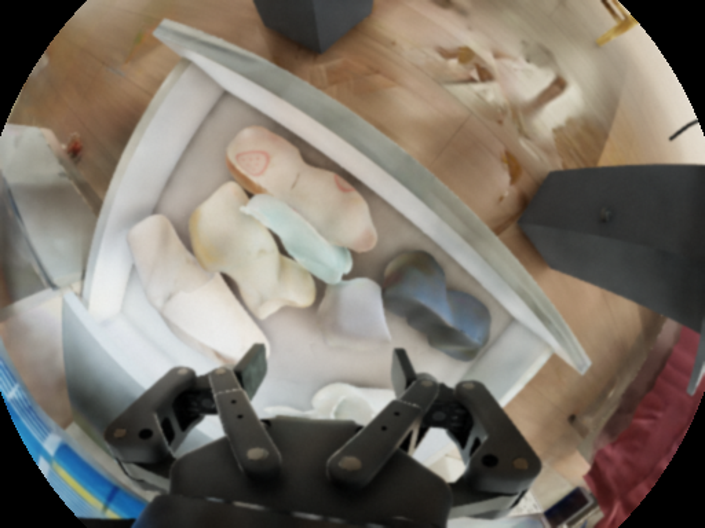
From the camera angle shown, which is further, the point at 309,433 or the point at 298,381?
the point at 298,381

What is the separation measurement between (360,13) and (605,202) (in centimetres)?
45.4

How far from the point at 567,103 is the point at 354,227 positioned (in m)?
0.574

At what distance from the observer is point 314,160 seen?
226mm

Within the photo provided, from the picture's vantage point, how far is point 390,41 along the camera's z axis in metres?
0.319

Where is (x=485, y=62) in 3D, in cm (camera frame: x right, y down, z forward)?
(24.3, -36.9, 32.6)

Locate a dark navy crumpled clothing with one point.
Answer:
(416, 274)

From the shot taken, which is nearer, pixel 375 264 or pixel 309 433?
pixel 309 433

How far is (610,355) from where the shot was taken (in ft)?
1.595

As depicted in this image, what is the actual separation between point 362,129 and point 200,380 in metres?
0.148

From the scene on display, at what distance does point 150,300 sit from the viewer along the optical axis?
7.66 inches

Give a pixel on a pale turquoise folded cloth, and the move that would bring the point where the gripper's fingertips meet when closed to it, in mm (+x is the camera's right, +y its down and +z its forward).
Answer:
(317, 261), offset (-12, -59, 37)

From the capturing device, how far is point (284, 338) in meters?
0.266

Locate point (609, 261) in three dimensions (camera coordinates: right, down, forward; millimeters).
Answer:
(328, -3, 213)

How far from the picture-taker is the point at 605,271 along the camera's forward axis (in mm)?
235

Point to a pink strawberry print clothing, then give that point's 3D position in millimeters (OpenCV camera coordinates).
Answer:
[267, 172], at (-69, -75, 194)

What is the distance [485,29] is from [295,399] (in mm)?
710

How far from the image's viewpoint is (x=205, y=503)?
2.3cm

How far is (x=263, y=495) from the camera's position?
4.5 centimetres

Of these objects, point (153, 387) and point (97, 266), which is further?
point (97, 266)
